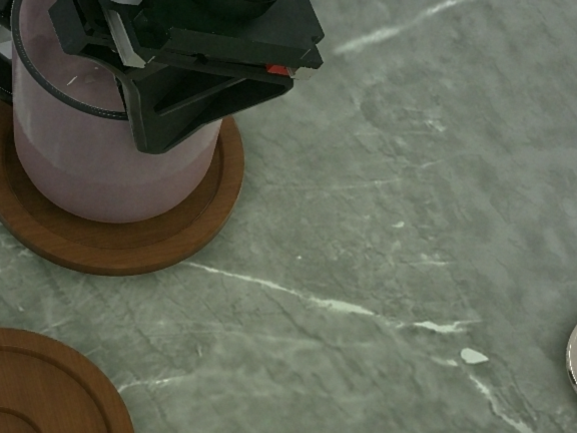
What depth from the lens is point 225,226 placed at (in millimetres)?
1039

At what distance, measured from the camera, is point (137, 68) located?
2.884 feet

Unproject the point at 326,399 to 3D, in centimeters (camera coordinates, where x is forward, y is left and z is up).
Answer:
(100.2, -1.5, -7.2)

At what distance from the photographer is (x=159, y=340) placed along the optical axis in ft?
3.304

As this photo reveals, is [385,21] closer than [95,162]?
No

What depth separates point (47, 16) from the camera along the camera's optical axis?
1.011 m

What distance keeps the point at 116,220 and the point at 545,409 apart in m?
0.188

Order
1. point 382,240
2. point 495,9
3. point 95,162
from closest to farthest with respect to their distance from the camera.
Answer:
point 95,162 → point 382,240 → point 495,9

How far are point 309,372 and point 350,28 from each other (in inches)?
6.77

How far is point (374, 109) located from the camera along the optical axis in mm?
1078

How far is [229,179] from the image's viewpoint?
104.1 centimetres

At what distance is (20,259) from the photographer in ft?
3.345

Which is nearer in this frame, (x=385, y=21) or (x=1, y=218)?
(x=1, y=218)

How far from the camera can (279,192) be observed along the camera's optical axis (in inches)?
41.36

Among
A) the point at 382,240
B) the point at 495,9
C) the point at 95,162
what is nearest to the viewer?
the point at 95,162

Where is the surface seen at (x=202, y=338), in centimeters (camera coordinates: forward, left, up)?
(101.0, 3.4, -4.9)

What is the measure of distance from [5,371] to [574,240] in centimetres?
24.5

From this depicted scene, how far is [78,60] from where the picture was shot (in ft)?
3.444

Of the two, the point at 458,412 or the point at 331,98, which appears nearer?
the point at 458,412

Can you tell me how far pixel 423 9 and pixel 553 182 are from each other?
0.102 m

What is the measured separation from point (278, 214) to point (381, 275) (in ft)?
0.163

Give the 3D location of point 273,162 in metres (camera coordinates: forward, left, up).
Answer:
(1.058, 0.006, 0.022)

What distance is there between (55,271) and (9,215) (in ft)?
0.095
